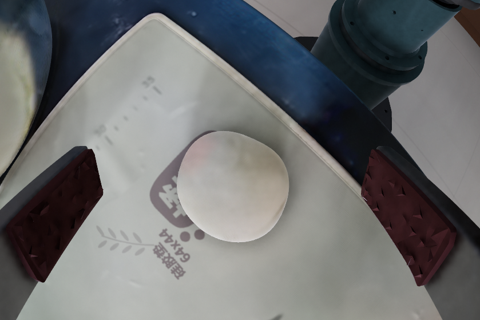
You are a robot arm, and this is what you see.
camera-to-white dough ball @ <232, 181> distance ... 12.9 cm.
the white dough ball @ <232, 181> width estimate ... 6.1 cm.
